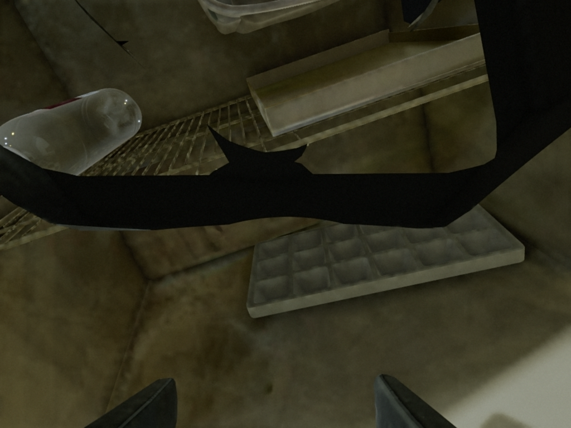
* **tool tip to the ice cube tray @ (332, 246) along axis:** 25.1 centimetres
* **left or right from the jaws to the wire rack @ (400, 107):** Right
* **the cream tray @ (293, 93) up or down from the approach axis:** Up
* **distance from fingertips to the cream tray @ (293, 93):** 25.3 centimetres
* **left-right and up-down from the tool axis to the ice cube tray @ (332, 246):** Right by 5.5 centimetres, then down by 4.1 centimetres
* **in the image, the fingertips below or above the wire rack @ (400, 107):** Below
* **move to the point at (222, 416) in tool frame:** Left by 4.5 centimetres, then down by 13.3 centimetres, then forward by 12.1 centimetres
